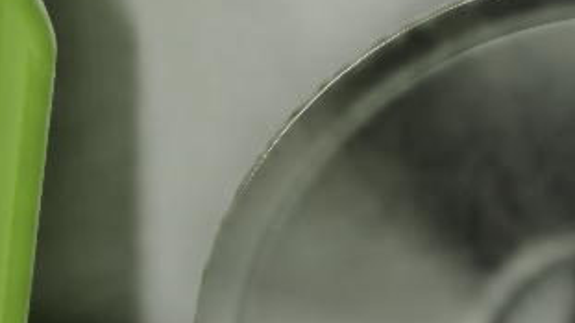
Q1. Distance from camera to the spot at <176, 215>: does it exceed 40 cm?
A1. No.

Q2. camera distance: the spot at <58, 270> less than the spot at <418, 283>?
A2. No.

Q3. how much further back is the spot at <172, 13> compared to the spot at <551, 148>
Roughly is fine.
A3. About 4 cm.

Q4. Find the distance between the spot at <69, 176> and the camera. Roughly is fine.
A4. About 23 cm.

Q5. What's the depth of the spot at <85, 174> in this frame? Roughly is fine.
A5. About 23 cm.

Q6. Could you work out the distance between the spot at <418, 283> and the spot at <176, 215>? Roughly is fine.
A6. About 6 cm.

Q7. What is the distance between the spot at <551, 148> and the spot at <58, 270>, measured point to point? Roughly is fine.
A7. About 9 cm.

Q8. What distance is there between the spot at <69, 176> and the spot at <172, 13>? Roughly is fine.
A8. About 3 cm.

